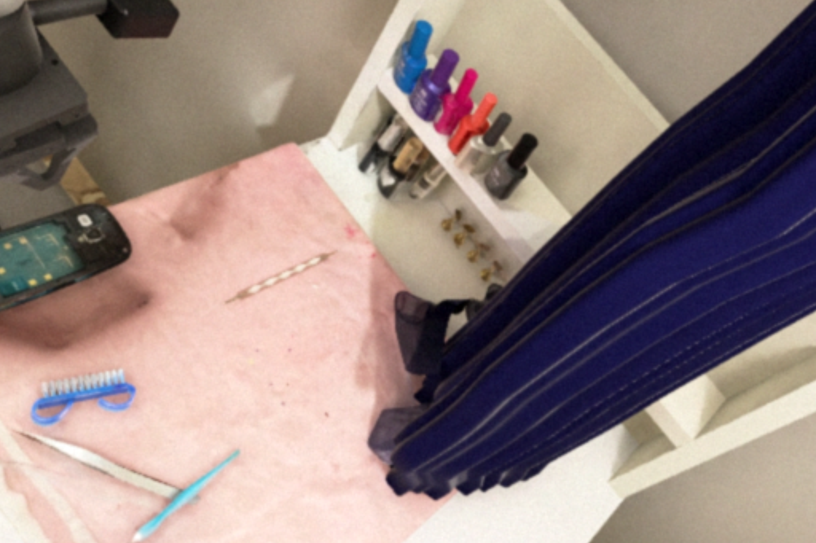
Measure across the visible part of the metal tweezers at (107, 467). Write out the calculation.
True span ≈ 11.8 cm
Edge pixels: (11, 427), (178, 496)
Apparent span = √((178 - 11)² + (496 - 427)²) = 181 px
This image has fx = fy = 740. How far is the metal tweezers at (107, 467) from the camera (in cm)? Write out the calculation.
Depth = focal length · true span / apparent span = 740 · 11.8 / 181 = 48.2 cm
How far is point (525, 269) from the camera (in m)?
0.55
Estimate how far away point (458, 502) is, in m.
0.64
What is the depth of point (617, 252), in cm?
37.5
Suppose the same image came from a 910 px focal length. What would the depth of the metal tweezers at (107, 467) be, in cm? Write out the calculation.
Depth = focal length · true span / apparent span = 910 · 11.8 / 181 = 59.3 cm
